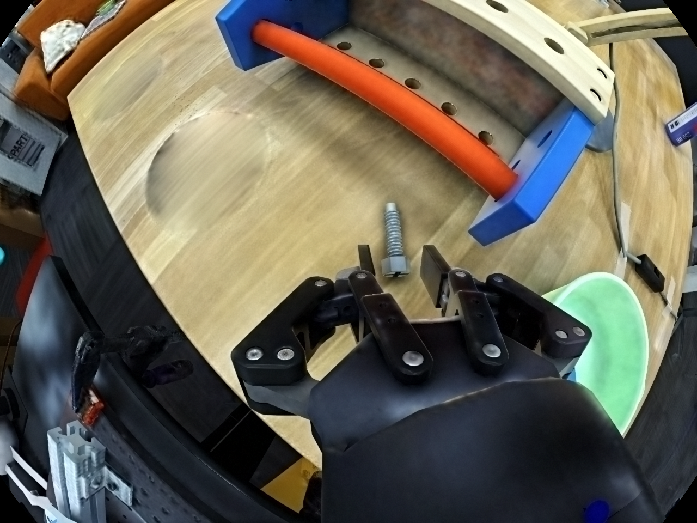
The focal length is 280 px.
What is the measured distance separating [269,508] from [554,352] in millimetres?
231

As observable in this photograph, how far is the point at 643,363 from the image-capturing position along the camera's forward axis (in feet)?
0.428

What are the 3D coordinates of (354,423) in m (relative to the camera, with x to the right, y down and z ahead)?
(0.001, 0.040, 0.062)

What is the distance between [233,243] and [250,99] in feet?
0.452

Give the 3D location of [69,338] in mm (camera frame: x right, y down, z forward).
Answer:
(-279, 77, 175)

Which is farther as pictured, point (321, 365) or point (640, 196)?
point (640, 196)

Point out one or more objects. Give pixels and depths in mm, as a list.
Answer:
- inline rocker switch [646, 268]: 179 mm
- toy workbench [488, 54]: 163 mm
- grey screw [395, 269]: 177 mm
- lamp cord [616, 206]: 194 mm

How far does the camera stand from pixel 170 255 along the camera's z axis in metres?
0.197

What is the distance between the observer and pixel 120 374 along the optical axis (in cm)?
17.3

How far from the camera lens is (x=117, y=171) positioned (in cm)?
21.0

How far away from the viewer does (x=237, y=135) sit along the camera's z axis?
0.213 m

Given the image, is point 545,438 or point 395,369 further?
point 395,369

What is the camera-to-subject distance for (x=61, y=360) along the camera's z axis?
0.171 m

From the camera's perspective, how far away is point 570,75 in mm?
91

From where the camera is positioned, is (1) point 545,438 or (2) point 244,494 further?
(2) point 244,494

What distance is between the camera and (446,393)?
69 millimetres

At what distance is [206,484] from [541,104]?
411mm

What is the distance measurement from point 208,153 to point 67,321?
0.739 ft
